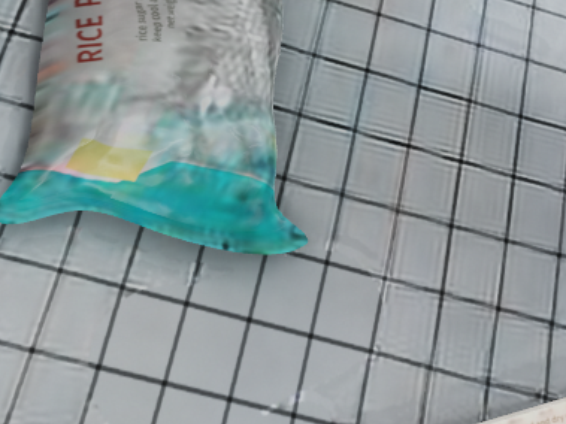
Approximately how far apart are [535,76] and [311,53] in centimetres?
16.6

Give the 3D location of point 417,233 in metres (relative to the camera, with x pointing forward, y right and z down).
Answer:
(0.453, 0.087, 0.014)

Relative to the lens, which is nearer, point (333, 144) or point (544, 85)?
point (333, 144)

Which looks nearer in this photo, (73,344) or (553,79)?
(73,344)

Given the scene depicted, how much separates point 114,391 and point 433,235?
22.0 cm

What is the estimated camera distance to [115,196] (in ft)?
1.34

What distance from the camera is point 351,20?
0.50 m

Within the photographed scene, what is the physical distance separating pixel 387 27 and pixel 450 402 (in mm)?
261

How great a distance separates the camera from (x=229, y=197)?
16.20 inches

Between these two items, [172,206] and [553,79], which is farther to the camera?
[553,79]

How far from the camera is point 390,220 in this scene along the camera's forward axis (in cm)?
45.3

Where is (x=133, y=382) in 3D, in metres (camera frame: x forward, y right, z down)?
(0.395, -0.084, 0.097)

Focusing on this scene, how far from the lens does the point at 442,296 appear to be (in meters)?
0.44

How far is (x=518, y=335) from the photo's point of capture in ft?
1.45

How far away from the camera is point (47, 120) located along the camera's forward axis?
41.3cm

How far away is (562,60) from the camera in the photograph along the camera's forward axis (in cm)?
51.8

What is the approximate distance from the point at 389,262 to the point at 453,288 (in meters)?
0.04

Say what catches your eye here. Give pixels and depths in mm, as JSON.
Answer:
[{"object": "snack bag", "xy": [141, 55], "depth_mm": 419}]
